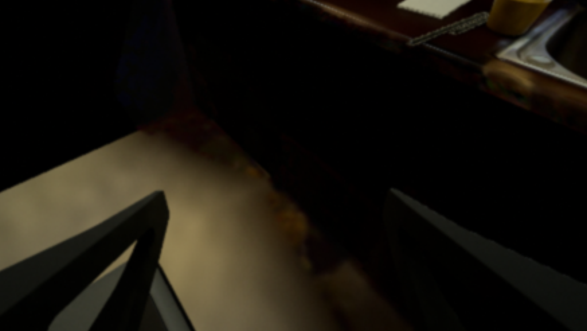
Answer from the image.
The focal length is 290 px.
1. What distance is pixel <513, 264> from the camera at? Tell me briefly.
I'd estimate 7.0 centimetres.
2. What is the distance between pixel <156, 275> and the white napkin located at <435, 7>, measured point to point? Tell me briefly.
Looks like 92.0 centimetres.
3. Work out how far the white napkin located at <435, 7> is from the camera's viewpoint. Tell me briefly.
Roughly 54.6 centimetres.
